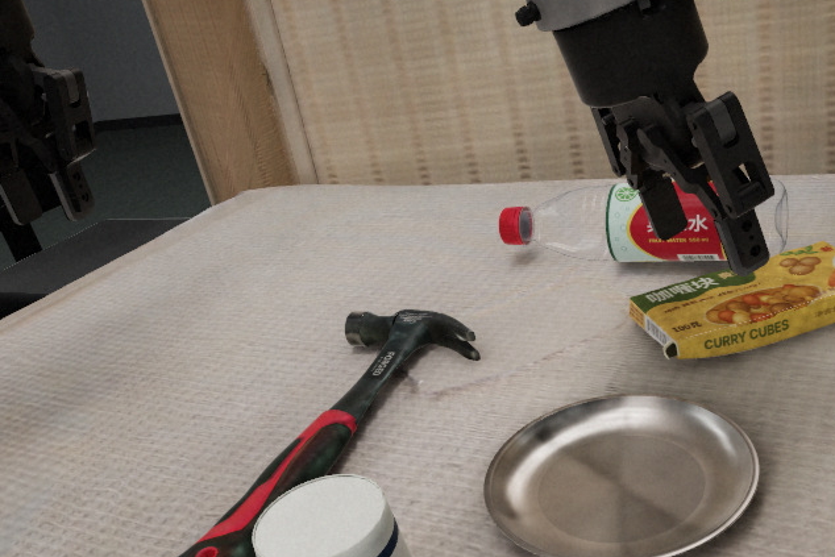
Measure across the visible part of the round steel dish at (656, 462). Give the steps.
True size ≈ 13.7 cm
Opposite edges: (484, 480), (758, 480)
Size in pixels = 758 − 484 = 274 px
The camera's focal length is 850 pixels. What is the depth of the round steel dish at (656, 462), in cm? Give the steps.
Distance from the camera = focal length × true size ÷ size in pixels = 850 × 13.7 ÷ 274 = 42.5 cm
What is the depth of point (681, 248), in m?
0.639
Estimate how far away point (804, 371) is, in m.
0.502
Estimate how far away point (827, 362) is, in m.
0.506
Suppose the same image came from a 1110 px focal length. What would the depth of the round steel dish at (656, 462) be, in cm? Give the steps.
Distance from the camera = focal length × true size ÷ size in pixels = 1110 × 13.7 ÷ 274 = 55.5 cm
